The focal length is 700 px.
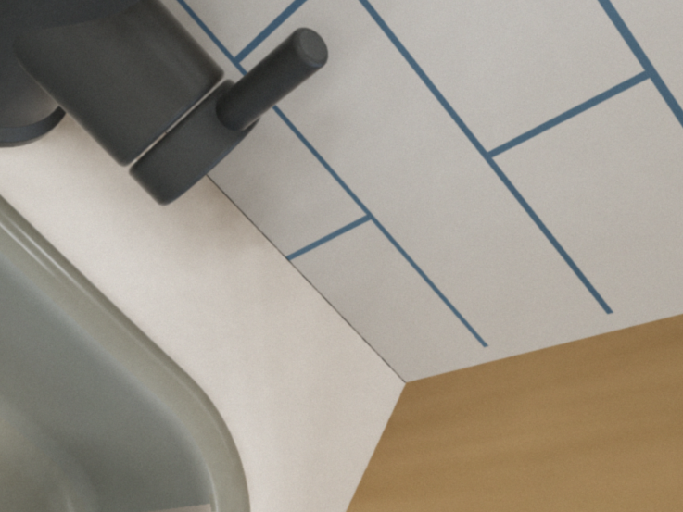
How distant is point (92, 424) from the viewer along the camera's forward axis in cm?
18.0

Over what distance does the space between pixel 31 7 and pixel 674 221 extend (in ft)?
0.417

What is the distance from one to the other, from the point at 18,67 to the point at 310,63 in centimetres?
5.9

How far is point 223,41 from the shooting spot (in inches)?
6.30

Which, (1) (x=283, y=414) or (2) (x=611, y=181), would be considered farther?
(1) (x=283, y=414)

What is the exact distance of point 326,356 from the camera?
201mm

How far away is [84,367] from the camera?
0.161 metres

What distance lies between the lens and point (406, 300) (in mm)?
192

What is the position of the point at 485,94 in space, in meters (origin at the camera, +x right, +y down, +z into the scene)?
(0.029, -0.032, 0.141)

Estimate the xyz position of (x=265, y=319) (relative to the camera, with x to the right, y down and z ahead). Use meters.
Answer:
(-0.021, 0.017, 0.191)

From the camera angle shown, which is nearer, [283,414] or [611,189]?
[611,189]

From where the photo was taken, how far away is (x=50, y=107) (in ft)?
0.509

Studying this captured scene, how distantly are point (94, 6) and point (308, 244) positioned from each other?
90 mm

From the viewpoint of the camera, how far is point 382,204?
0.172 m

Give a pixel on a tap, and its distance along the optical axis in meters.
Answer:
(183, 143), 0.132 meters

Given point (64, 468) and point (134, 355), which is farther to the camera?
point (64, 468)

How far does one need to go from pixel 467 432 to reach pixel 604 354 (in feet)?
0.129

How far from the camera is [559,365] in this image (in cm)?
17.2
